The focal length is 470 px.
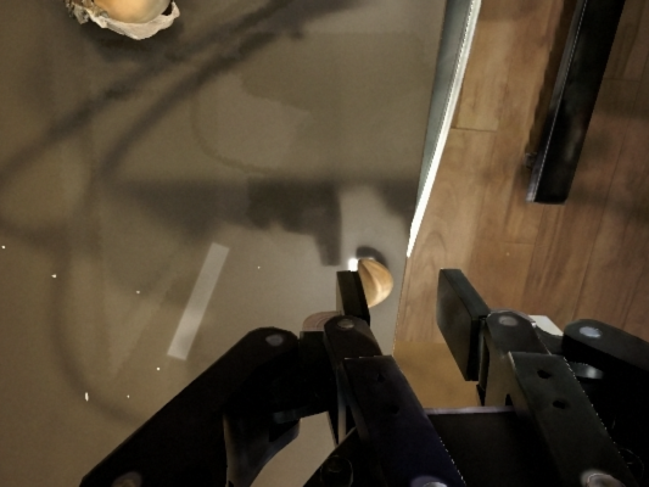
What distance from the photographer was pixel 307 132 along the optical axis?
0.573 ft

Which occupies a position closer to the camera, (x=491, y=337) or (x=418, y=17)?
(x=491, y=337)

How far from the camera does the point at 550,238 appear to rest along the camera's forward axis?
1.180 meters

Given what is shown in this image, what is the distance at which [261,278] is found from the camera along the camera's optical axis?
193 millimetres

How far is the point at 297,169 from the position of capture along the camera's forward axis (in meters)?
0.179

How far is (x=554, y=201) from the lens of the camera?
1054 millimetres

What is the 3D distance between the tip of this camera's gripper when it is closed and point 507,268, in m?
1.125

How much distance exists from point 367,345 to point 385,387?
2.3 centimetres

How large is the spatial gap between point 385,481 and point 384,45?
5.59 inches

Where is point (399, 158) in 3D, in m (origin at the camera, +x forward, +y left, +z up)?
(0.179, -0.029, 0.032)

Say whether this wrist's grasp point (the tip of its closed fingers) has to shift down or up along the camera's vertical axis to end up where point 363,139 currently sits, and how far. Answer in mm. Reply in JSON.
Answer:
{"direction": "up", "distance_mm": 57}

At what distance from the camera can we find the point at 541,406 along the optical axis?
8.6 cm

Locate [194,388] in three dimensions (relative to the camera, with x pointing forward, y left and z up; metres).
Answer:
(0.098, 0.027, -0.030)

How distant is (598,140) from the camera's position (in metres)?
1.102

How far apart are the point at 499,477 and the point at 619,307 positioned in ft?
4.617

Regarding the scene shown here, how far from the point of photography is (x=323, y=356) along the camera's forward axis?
11.9cm

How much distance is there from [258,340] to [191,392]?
2.3cm

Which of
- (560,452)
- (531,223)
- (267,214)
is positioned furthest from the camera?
(531,223)

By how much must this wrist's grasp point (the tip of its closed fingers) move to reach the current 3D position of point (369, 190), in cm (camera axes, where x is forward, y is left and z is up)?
(1.3, 0.9, 3.9)

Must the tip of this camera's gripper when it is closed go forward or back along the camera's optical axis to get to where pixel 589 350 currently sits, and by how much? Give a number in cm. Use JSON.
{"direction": "back", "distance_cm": 5.7}

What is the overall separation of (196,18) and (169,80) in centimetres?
2.3

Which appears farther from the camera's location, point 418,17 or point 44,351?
point 44,351

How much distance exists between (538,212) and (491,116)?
272 mm

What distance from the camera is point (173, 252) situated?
18.8cm

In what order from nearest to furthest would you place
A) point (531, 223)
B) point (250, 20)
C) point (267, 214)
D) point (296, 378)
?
point (296, 378)
point (250, 20)
point (267, 214)
point (531, 223)

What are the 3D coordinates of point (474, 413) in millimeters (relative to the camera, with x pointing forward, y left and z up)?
(94, -30, -34)
